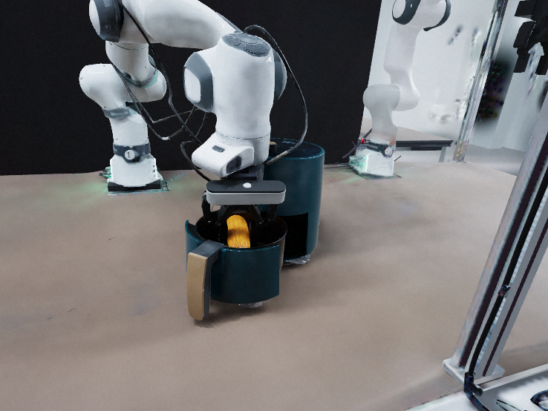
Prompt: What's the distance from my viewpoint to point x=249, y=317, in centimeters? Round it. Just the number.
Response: 59

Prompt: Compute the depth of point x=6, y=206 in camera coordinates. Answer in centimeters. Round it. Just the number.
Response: 96

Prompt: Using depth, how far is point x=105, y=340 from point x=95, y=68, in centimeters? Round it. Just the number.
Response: 81

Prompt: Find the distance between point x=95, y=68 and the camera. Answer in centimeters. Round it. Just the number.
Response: 96

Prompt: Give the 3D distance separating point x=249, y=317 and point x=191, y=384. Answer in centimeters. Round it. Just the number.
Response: 16

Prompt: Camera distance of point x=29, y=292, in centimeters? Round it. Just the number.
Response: 62

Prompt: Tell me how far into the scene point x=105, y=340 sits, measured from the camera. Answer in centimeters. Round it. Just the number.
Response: 52

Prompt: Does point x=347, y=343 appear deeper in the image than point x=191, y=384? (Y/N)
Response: Y

